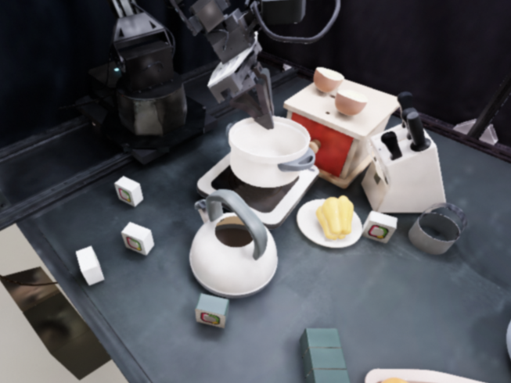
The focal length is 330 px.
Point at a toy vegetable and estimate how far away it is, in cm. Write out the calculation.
Position in the image: (343, 211)
Edges: (333, 197), (337, 237)
Size in pixels = sqrt((337 - 333)**2 + (237 - 197)**2) = 40 px
Real size ~ 6.3 cm
Distance from the camera = focal length * real size / size in pixels = 330 * 6.3 / 40 = 52.0 cm
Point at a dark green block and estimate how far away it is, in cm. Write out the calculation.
Position in the image: (311, 359)
Edges: (302, 363), (343, 355)
Size in pixels = sqrt((343 - 302)**2 + (363 - 355)**2) = 42 px
Real size ~ 4.7 cm
Distance from the camera = focal length * real size / size in pixels = 330 * 4.7 / 42 = 36.9 cm
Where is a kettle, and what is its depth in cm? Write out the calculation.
Position in the image: (242, 270)
Edges: (233, 191), (233, 297)
Size in pixels = 297 - 191 = 106 px
Real size ~ 14.0 cm
Distance from the camera = focal length * real size / size in pixels = 330 * 14.0 / 106 = 43.6 cm
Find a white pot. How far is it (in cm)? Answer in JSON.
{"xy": [263, 148], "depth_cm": 53.3}
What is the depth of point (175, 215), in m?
0.53
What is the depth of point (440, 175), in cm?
46.7
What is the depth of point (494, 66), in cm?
57.9
